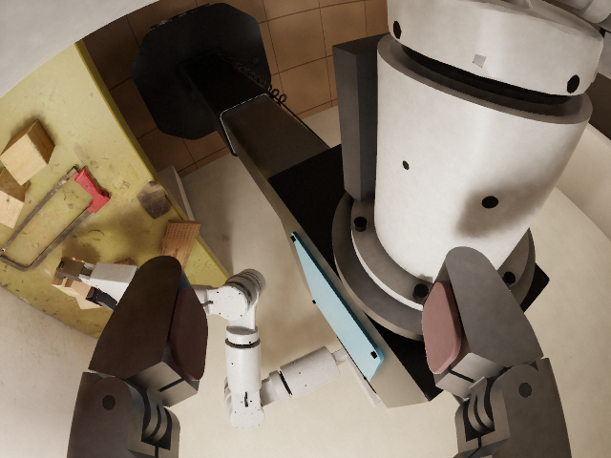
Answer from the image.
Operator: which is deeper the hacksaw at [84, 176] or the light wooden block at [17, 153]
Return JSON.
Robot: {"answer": "hacksaw"}
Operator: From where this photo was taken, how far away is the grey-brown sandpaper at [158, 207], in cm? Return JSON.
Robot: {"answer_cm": 67.3}
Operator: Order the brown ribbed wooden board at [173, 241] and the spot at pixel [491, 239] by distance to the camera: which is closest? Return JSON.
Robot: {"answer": "spot at pixel [491, 239]"}
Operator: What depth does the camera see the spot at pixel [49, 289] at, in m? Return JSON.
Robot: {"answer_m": 0.615}
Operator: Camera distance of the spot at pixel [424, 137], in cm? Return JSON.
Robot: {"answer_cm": 10.9}
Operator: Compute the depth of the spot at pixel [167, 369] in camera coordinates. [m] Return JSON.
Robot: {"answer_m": 0.077}
